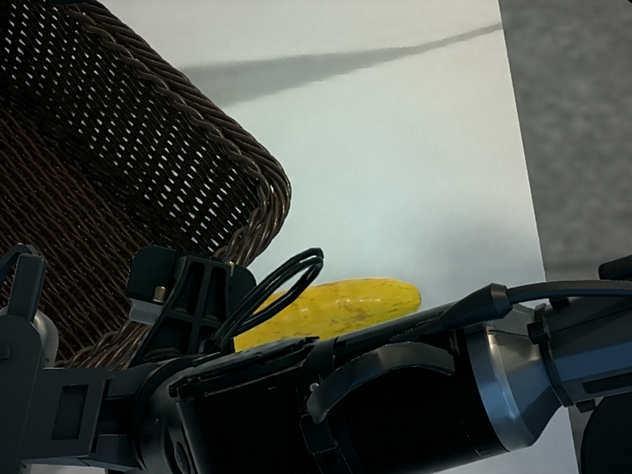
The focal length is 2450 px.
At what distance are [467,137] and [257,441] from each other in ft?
1.929

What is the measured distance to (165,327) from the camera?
1.030m

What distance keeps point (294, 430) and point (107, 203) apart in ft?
1.805

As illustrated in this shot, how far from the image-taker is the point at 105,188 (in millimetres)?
1403

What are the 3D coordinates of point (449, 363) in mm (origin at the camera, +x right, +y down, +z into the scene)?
(46, 43, 842)

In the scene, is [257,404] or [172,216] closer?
[257,404]

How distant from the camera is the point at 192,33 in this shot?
147.7 centimetres

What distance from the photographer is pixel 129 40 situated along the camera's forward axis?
1.353 m

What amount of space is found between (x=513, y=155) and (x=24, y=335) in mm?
516

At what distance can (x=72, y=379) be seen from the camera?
37.89 inches

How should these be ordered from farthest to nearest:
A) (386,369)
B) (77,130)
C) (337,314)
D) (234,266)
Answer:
(77,130), (337,314), (234,266), (386,369)

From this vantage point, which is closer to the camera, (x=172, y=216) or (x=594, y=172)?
(x=172, y=216)

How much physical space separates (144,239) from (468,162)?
0.637 feet

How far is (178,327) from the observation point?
1.032 metres

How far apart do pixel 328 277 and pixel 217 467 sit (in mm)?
505

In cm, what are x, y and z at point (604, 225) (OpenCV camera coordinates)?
(27.1, -1.0, 230.8)

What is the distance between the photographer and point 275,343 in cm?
88.8

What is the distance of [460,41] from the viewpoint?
147.0 centimetres

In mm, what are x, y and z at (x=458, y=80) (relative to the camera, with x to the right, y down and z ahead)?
(85, -93, 1453)

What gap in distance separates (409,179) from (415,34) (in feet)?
0.357

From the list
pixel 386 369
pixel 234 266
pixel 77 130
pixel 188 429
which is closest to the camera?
pixel 386 369

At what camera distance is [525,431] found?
2.806ft
